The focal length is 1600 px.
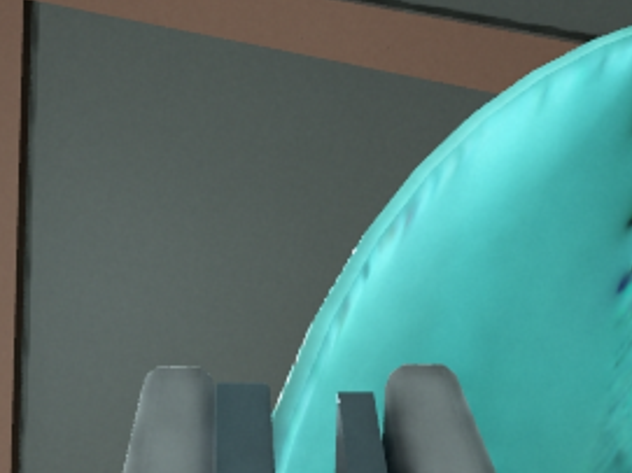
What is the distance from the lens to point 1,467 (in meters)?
0.897

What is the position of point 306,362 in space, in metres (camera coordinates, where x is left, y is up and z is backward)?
(0.001, -0.008, -0.102)

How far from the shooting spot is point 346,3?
722mm

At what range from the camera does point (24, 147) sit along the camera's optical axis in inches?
33.00

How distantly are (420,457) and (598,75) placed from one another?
0.225 feet

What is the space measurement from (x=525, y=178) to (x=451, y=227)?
1.3cm

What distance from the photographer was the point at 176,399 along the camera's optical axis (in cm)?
8.5

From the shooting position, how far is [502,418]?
16.4 cm

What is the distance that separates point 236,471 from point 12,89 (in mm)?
768

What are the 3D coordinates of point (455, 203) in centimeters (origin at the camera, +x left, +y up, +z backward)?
(-1.1, 0.3, -12.8)

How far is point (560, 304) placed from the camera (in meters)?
0.161

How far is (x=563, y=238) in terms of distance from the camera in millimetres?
154

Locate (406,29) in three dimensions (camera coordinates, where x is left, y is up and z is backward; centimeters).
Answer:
(-3.9, 9.0, -71.1)

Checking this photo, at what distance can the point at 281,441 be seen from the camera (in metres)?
0.097

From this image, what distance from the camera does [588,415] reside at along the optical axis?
177 millimetres
